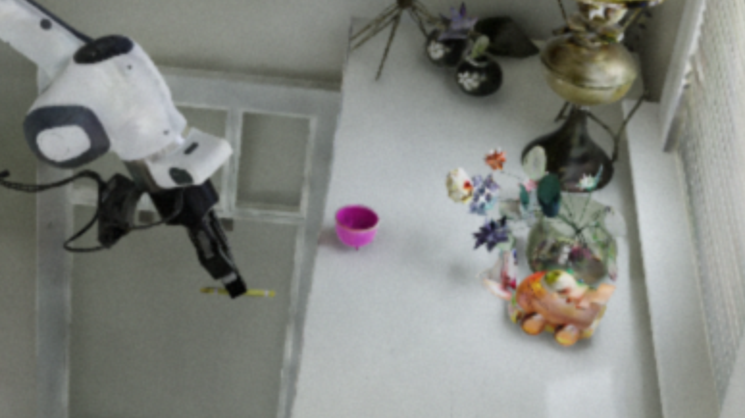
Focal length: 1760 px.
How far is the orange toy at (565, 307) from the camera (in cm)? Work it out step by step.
True size ≈ 11.0 cm
Edges: (515, 289), (600, 320)
Size in the image = √((600 - 515)² + (320 - 289)²) = 90 px
Depth = focal length · true size / size in the image = 1760 · 11.0 / 90 = 215.1 cm
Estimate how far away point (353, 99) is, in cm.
256.5
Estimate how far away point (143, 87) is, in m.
1.99
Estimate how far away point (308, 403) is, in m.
2.01
